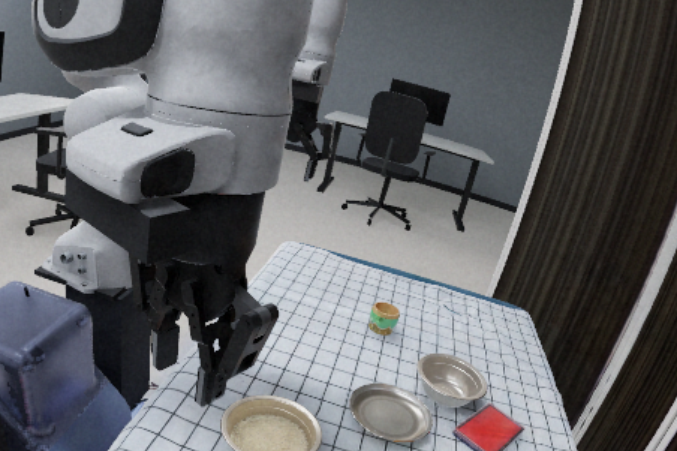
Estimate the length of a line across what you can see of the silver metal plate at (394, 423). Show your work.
Physical size ≈ 14.1 cm
Opposite edges: (349, 399), (432, 427)
Size in the image = sqrt((432 - 349)^2 + (427 - 399)^2) = 88 px
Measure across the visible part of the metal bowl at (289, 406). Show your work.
Physical size ≈ 13.3 cm
Opposite edges: (221, 433), (322, 433)
Size in the image = 322 - 221 = 101 px
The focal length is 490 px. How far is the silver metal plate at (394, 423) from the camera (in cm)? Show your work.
Depth = focal length * physical size / size in the image = 490 * 14.1 / 88 = 78.5 cm
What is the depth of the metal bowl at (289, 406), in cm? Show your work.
Depth = focal length * physical size / size in the image = 490 * 13.3 / 101 = 64.5 cm
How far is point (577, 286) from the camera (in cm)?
125.1
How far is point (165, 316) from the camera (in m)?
0.369
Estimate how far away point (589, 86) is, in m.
1.114
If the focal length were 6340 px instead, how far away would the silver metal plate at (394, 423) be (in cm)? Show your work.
Depth = focal length * physical size / size in the image = 6340 * 14.1 / 88 = 1015.8 cm
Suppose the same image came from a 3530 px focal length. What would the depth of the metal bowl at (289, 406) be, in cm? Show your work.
Depth = focal length * physical size / size in the image = 3530 * 13.3 / 101 = 464.8 cm
